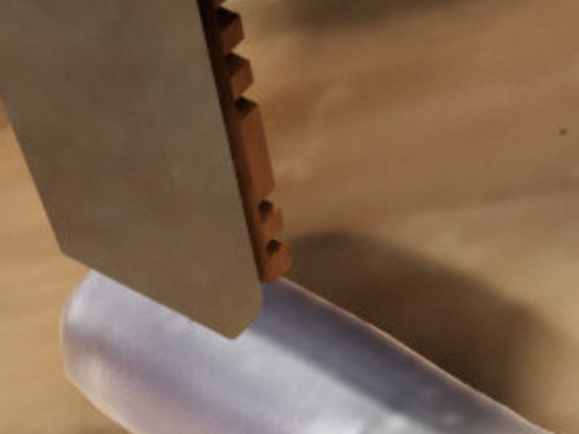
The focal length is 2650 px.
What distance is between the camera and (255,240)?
0.596 ft

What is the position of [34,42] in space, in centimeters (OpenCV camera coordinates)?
(-1.6, -1.1, 16.8)

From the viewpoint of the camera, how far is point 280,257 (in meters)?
0.183

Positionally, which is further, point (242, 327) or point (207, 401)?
point (207, 401)

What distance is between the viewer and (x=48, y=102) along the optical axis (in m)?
0.173

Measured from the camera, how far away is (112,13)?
0.158 metres

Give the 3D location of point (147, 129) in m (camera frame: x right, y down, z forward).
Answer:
(-0.009, -0.005, 0.167)

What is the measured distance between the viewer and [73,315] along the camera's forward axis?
32.1 centimetres

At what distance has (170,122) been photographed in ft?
0.546

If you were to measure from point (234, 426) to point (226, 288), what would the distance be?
0.117m

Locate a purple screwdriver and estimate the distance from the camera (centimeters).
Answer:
(234,414), 29.6 centimeters

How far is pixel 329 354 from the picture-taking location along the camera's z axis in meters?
0.294

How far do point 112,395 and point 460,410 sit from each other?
4.9cm

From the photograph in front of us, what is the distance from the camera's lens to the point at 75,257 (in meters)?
0.189

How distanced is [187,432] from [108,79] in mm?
140

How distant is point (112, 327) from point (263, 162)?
0.139 meters
